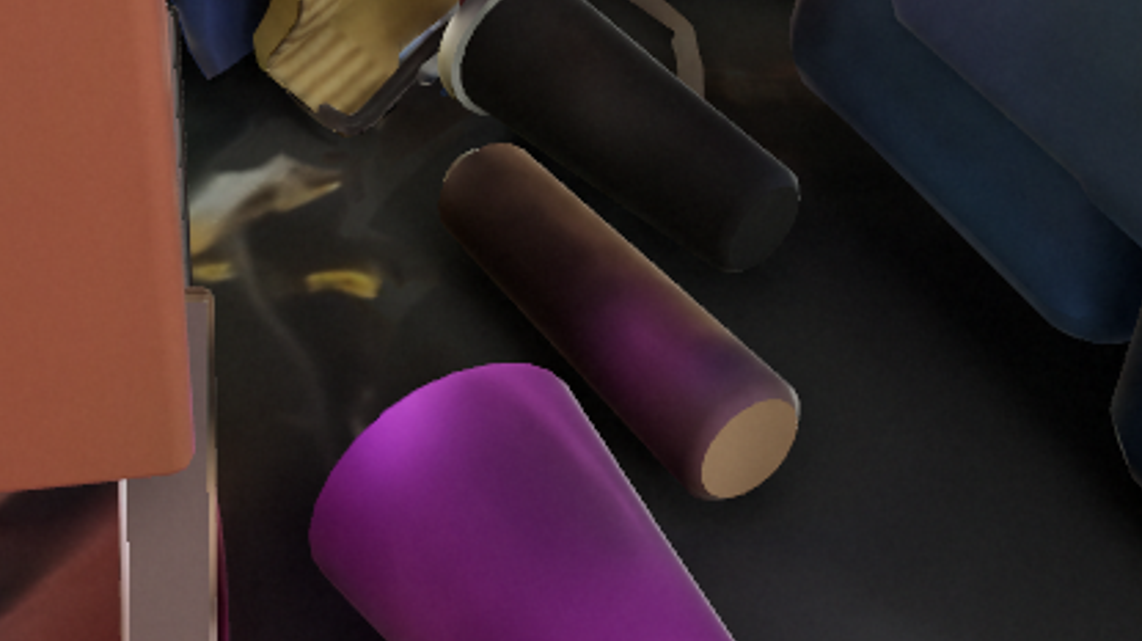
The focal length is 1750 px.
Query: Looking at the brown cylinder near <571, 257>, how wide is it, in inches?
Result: 1.2
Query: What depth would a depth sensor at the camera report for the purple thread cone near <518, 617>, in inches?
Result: 11.5
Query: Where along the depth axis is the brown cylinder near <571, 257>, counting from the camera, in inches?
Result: 15.5
